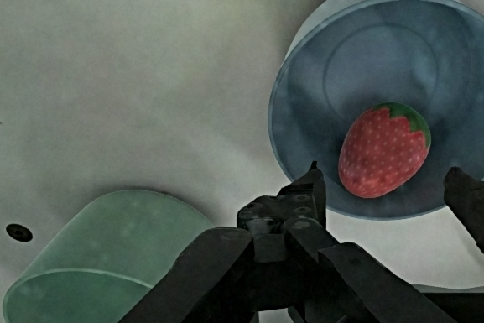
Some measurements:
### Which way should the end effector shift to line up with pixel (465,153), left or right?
right

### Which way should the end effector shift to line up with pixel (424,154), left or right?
right

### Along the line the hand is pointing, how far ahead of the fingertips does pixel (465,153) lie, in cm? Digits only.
2.6

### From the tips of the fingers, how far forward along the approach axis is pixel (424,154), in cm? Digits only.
2.0

